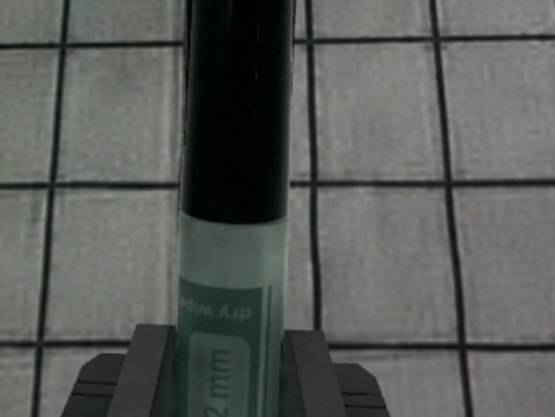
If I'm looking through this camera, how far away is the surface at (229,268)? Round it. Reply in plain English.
Approximately 14 cm.

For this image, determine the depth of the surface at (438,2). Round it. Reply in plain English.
Roughly 31 cm from the viewpoint.

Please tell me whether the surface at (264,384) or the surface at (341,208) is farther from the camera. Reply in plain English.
The surface at (341,208), I'd say.

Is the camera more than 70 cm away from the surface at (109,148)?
no

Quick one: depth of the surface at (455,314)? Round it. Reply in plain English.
Approximately 28 cm.

